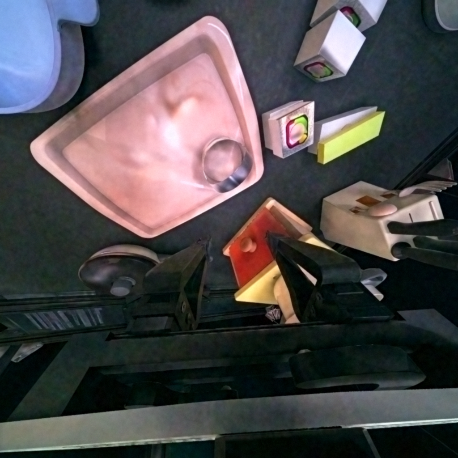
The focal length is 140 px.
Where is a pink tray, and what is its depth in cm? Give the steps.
Position in the image: (114, 143)
Edges: (82, 199), (247, 87)
Apparent size = √((247 − 82)² + (199 − 87)²) = 199 px
Actual size ≈ 22.5 cm
Distance from the camera = focal length × actual size / apparent size = 140 × 22.5 / 199 = 15.8 cm
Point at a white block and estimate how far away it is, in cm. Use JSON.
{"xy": [332, 57], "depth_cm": 11.7}
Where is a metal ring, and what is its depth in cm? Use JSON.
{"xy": [247, 163], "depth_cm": 13.0}
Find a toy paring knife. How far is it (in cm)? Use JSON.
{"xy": [429, 226], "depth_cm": 13.8}
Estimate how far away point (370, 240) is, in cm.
20.5
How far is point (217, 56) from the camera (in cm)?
12.1
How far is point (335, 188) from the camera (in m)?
0.262
